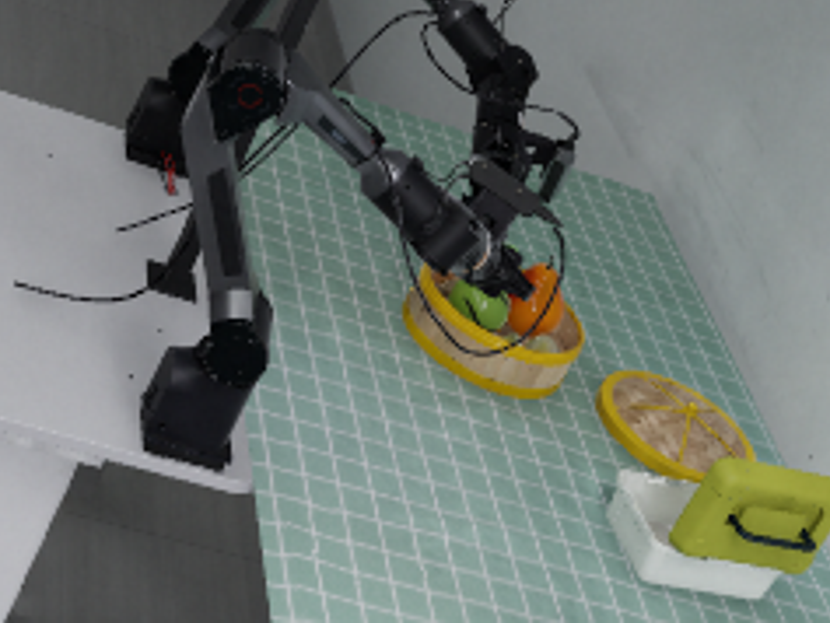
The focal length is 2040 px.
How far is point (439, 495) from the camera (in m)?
2.194
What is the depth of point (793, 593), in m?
2.337
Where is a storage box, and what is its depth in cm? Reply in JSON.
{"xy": [786, 523], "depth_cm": 217.6}
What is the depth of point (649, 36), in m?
3.442
